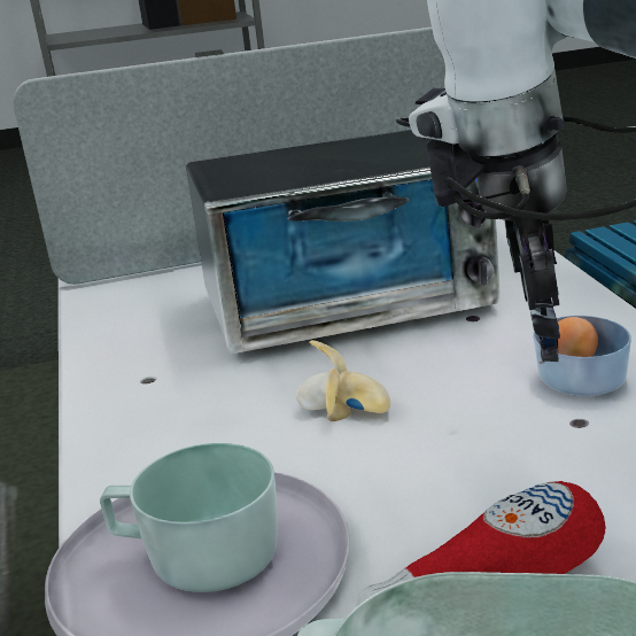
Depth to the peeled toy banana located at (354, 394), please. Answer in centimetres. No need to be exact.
108 centimetres.
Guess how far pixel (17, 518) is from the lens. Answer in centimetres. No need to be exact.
199 centimetres.
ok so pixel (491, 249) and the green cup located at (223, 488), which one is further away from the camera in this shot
Pixel (491, 249).
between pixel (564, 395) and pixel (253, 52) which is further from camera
Pixel (253, 52).
